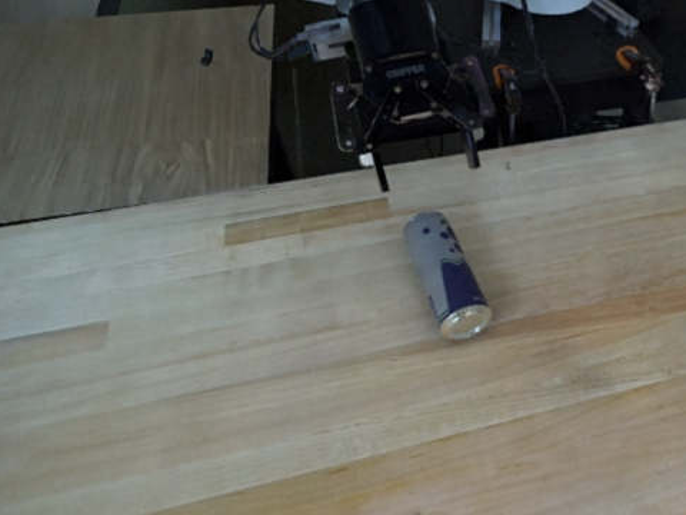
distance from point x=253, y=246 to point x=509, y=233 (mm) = 289
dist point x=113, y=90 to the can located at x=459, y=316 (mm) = 651
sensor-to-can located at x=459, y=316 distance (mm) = 497
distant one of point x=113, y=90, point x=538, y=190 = point x=113, y=90
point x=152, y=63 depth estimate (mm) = 934
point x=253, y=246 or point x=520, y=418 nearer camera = point x=520, y=418
